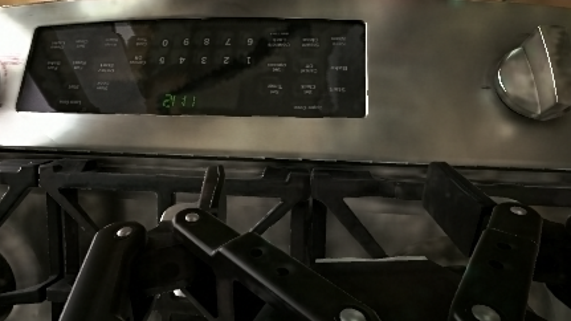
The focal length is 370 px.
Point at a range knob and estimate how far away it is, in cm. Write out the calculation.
Position in the image: (541, 94)
Opposite edges: (525, 39), (550, 119)
Span in the image = sqrt((550 - 525)**2 + (119 - 39)**2) = 84 px
Actual span ~ 5.6 cm
Depth = focal length * actual span / span in the image = 370 * 5.6 / 84 = 24.7 cm
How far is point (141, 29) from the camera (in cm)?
32.7
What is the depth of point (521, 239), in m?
0.093
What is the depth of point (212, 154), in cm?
28.3
